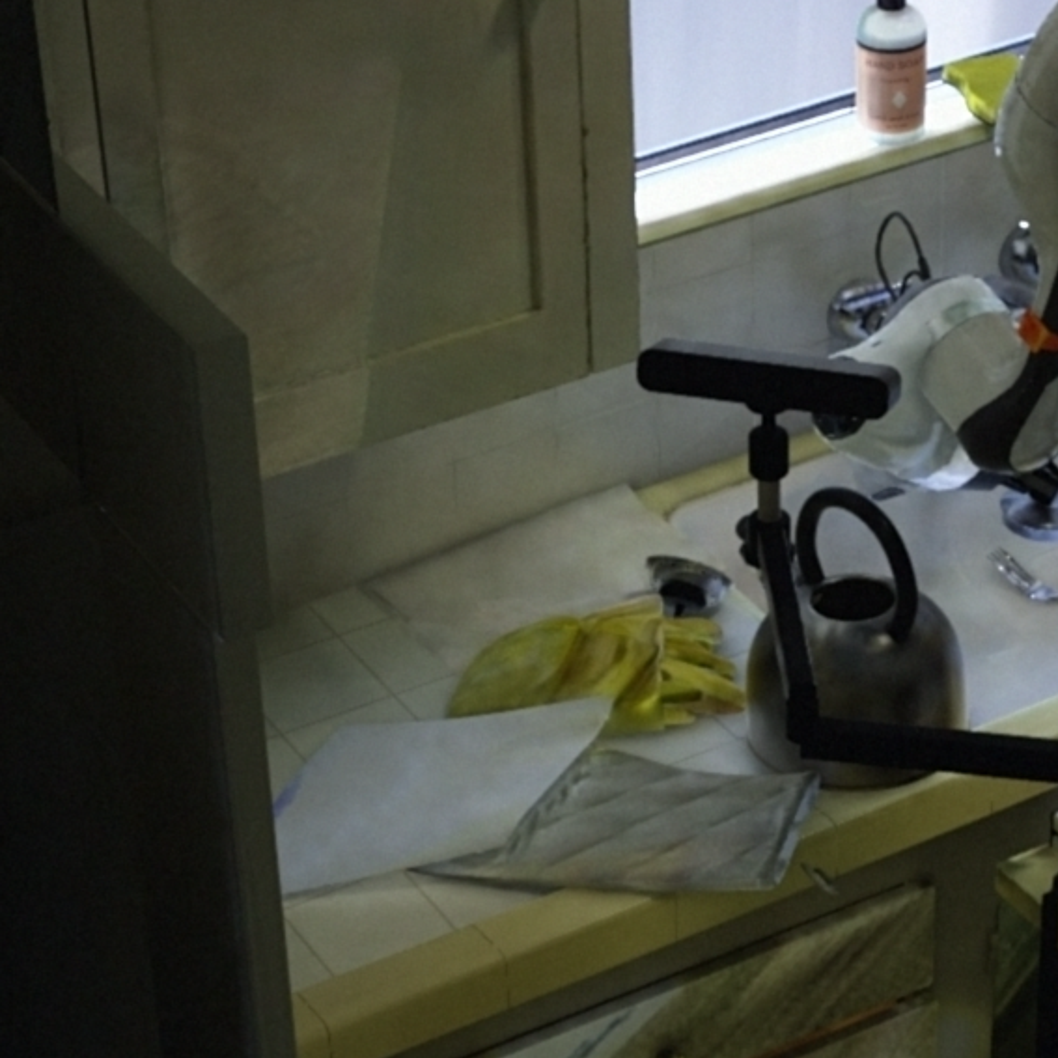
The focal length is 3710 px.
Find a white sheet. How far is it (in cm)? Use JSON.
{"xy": [439, 765], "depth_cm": 311.9}
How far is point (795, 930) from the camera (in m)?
3.110
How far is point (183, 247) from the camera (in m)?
2.753
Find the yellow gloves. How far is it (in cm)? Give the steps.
Pixel: (668, 655)
Edge pixels: (449, 704), (712, 650)
Apparent span = sqrt((712 - 449)^2 + (704 - 650)^2) = 268 px
Real span ≈ 23.6 cm
Depth = focal length * real span / apparent span = 3710 * 23.6 / 268 = 326.7 cm
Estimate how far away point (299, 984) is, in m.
2.915
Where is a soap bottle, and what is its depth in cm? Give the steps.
Pixel: (894, 99)
Edge pixels: (891, 11), (891, 145)
Apparent span = 145 - 11 = 134 px
Real span ≈ 12.9 cm
Depth = focal length * real span / apparent span = 3710 * 12.9 / 134 = 357.2 cm
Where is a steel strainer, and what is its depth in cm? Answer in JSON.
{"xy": [693, 592], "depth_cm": 330.3}
